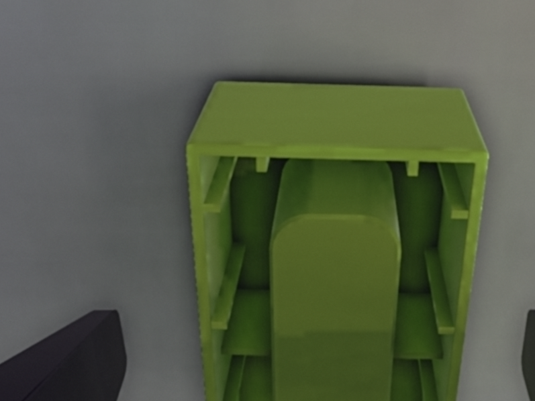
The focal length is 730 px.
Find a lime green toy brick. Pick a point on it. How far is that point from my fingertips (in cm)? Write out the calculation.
Where the fingertips would meet: at (323, 335), depth ≈ 9.5 cm
Lime green toy brick: at (375, 335), depth ≈ 8.7 cm
Forward = object depth − fingertip depth = 8.7 − 9.5 = -0.8 cm
Right of the fingertips ≈ 0.6 cm
Down from the fingertips ≈ -0.2 cm
Total distance = √(forward² + right² + down²) = √((-0.8)² + 0.6² + (-0.2)²) = 1.0 cm
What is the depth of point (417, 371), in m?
0.112
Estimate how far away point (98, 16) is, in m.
0.094
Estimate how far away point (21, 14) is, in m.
0.094
